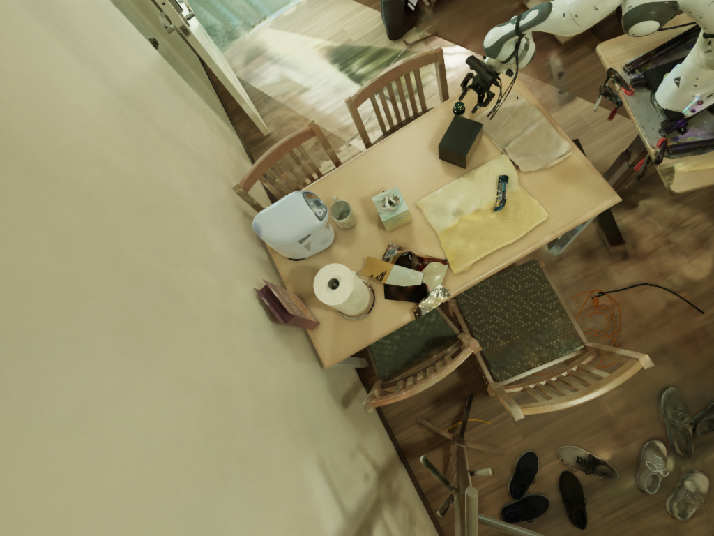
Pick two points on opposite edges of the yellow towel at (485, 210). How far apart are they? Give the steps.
Physical span ~ 37.7 cm
Edge pixels: (439, 237), (524, 189)
Apparent span = sqrt((524 - 439)**2 + (237 - 189)**2) = 98 px
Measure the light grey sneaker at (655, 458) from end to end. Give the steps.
Physical span ~ 24.7 cm
Edge pixels: (648, 493), (659, 440)
Apparent span = sqrt((659 - 648)**2 + (493 - 440)**2) = 54 px
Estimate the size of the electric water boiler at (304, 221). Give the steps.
Physical span ~ 26.8 cm
Edge pixels: (268, 244), (327, 208)
Apparent span = sqrt((327 - 268)**2 + (244 - 208)**2) = 69 px
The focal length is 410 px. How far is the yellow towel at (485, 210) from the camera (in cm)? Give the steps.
Distance from the camera = focal length * physical span / apparent span = 410 * 37.7 / 98 = 157.7 cm
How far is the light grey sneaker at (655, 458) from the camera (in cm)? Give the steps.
Distance from the camera = focal length * physical span / apparent span = 410 * 24.7 / 54 = 187.5 cm
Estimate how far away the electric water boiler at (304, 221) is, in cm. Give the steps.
Distance from the camera = focal length * physical span / apparent span = 410 * 26.8 / 69 = 159.2 cm
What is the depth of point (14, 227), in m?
0.64
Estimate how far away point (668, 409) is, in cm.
194.7
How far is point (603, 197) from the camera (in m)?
1.54
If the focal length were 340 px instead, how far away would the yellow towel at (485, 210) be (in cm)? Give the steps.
Distance from the camera = focal length * physical span / apparent span = 340 * 37.7 / 98 = 130.8 cm
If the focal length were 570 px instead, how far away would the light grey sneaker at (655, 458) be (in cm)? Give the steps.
Distance from the camera = focal length * physical span / apparent span = 570 * 24.7 / 54 = 260.7 cm
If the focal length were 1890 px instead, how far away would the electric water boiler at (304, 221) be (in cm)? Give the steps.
Distance from the camera = focal length * physical span / apparent span = 1890 * 26.8 / 69 = 734.1 cm
